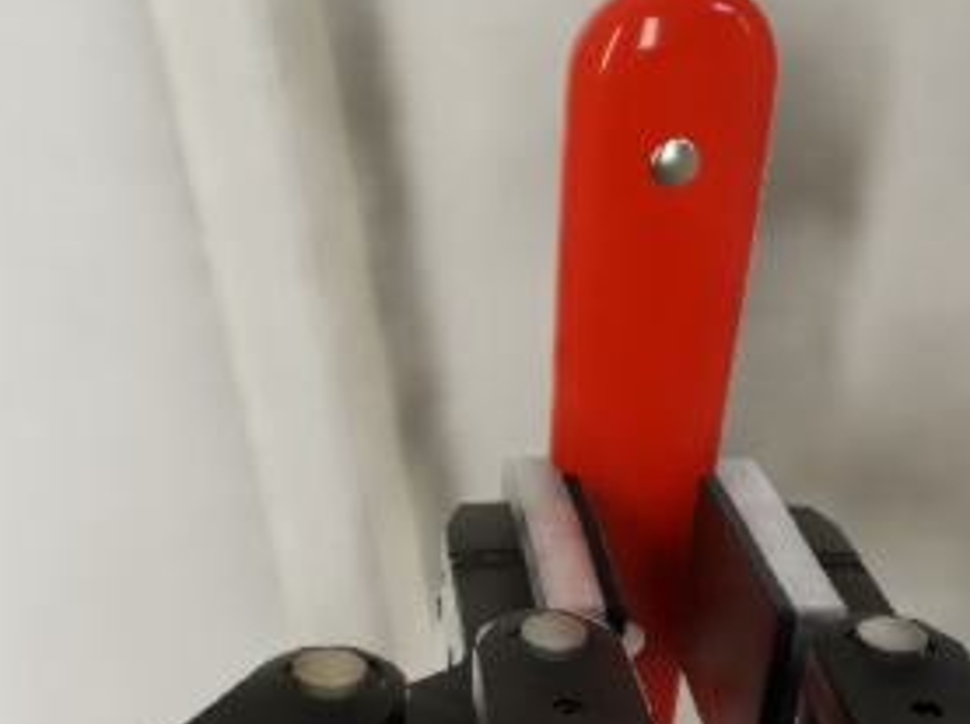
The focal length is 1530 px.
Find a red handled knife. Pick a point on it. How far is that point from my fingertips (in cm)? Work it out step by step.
Where the fingertips would meet: at (617, 544), depth ~ 16.7 cm
Red handled knife: at (632, 222), depth ~ 14.3 cm
Forward = object depth - fingertip depth = 14.3 - 16.7 = -2.4 cm
Right of the fingertips ~ -0.4 cm
Down from the fingertips ~ -3.0 cm
Total distance = sqrt(forward**2 + right**2 + down**2) = sqrt((-2.4)**2 + (-0.4)**2 + (-3.0)**2) = 3.9 cm
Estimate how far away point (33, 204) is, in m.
0.196
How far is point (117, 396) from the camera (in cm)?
20.9
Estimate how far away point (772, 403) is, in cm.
20.0
